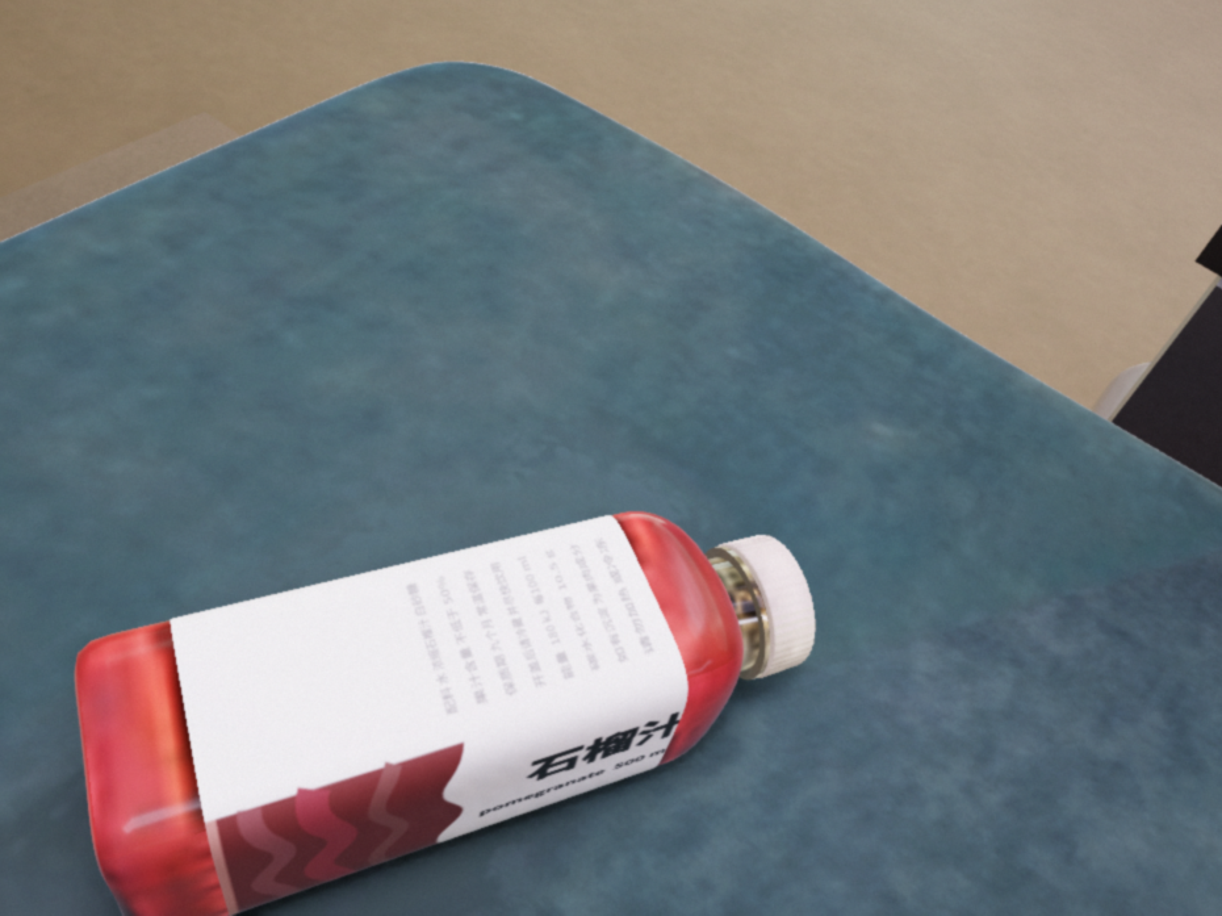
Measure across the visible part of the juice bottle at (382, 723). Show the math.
Actual size: about 16.6 cm
Endpoints: (86, 794), (769, 632)
Size in the image = sqrt((769 - 86)^2 + (794 - 632)^2) = 702 px
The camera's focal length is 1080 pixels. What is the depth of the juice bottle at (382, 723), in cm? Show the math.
Depth = focal length * actual size / size in the image = 1080 * 16.6 / 702 = 25.5 cm
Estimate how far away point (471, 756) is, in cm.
24.5
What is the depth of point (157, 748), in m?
0.23
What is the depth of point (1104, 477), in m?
0.43
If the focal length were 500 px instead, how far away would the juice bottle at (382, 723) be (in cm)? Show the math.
Depth = focal length * actual size / size in the image = 500 * 16.6 / 702 = 11.8 cm
